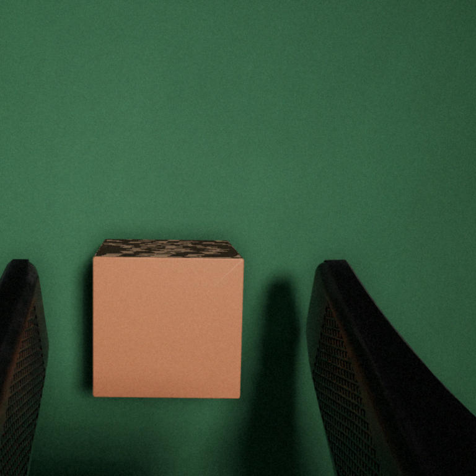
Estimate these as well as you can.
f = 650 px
**Question for the scene: gripper goes 9 cm ahead in its facing direction — is the surface at <70, 110> still beyond it? (yes/no)**
No

**Question for the scene: gripper goes 8 cm ahead in its facing direction — is the surface at <254, 13> still beyond it? (yes/no)**
No

**Question for the scene: gripper goes 4 cm ahead in its facing direction — is the surface at <404, 277> still beyond it? (yes/no)**
No

**lateral offset of the surface at <254, 13> from the gripper fingers in centimeters? Number only. Positive means left.**
-1.9

